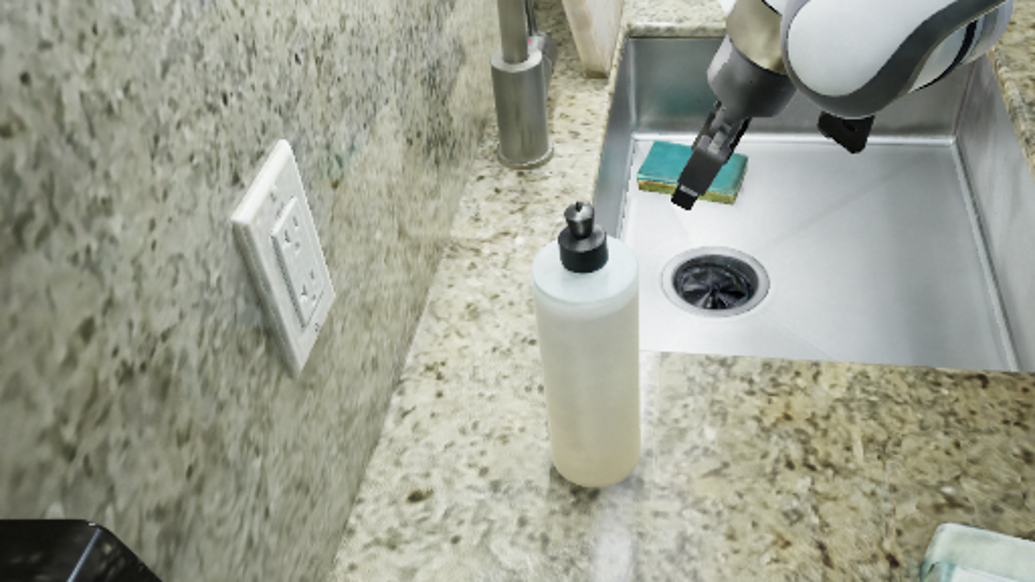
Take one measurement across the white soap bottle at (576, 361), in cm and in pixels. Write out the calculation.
True size: about 5.8 cm
Opposite edges: (541, 362), (638, 361)
Size in pixels = sqrt((638 - 541)^2 + (362 - 361)^2) = 97 px
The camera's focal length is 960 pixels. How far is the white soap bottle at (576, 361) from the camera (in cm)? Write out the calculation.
Distance = focal length * true size / size in pixels = 960 * 5.8 / 97 = 57.4 cm
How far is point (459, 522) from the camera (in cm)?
63.2
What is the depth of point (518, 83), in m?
0.862
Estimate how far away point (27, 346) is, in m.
0.325
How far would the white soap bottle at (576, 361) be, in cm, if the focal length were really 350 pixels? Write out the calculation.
Distance = focal length * true size / size in pixels = 350 * 5.8 / 97 = 20.9 cm
